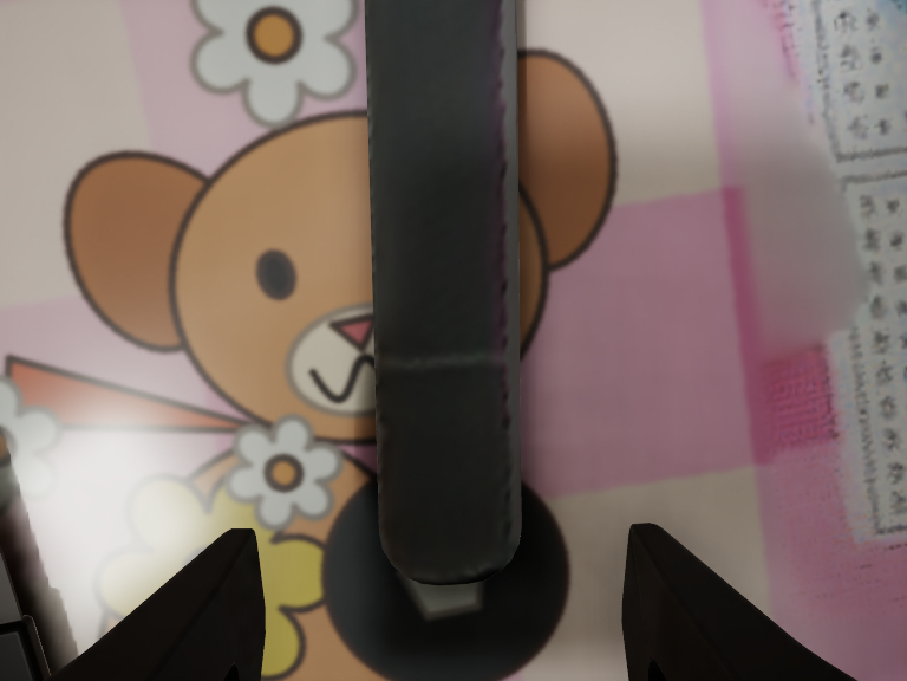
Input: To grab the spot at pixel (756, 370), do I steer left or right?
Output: Right, I think.
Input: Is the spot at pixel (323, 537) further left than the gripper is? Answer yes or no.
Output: Yes.
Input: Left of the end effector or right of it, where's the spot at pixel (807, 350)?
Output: It's right for the spot at pixel (807, 350).
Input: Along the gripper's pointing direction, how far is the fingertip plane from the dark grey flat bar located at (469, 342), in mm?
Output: I'd say 32 mm.
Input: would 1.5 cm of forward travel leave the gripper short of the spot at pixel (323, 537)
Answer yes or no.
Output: Yes.
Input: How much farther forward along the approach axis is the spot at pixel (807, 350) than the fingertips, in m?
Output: Around 0.035 m forward.
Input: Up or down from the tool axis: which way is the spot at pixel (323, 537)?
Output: Shift down.
